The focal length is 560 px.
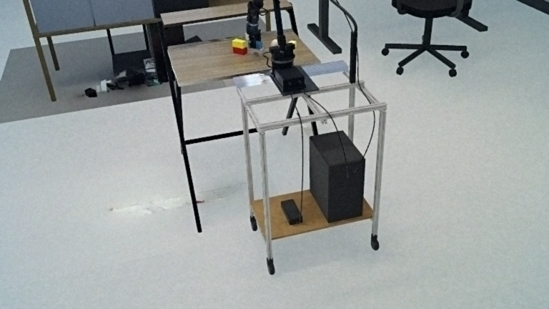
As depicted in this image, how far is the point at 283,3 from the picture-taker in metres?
2.791

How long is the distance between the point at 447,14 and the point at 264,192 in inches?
90.04

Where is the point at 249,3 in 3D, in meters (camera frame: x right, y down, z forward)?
(-0.109, -0.648, 2.402)

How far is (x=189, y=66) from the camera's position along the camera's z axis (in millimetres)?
2500

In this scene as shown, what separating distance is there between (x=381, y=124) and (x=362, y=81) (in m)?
0.228

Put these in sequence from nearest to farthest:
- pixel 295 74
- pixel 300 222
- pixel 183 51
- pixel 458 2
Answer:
1. pixel 295 74
2. pixel 300 222
3. pixel 183 51
4. pixel 458 2

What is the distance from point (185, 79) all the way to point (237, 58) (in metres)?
0.299

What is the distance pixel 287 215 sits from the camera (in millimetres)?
2403

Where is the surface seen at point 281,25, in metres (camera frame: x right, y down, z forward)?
(0.027, -0.520, 2.248)

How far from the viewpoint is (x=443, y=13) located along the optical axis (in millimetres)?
3751

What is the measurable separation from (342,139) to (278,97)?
0.364 metres

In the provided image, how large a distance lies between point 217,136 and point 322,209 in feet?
3.165

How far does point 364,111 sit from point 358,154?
24.9 centimetres

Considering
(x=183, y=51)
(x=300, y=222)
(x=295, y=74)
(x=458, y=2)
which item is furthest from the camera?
(x=458, y=2)

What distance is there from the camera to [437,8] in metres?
3.740

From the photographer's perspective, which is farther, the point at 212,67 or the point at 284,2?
the point at 284,2

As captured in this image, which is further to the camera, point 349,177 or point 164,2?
point 164,2

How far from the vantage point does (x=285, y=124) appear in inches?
80.32

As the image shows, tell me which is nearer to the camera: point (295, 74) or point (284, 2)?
point (295, 74)

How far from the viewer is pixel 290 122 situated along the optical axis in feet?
6.681

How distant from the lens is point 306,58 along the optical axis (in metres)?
2.525

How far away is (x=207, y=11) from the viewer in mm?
2729

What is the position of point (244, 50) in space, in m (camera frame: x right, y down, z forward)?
(-0.137, -0.480, 2.578)
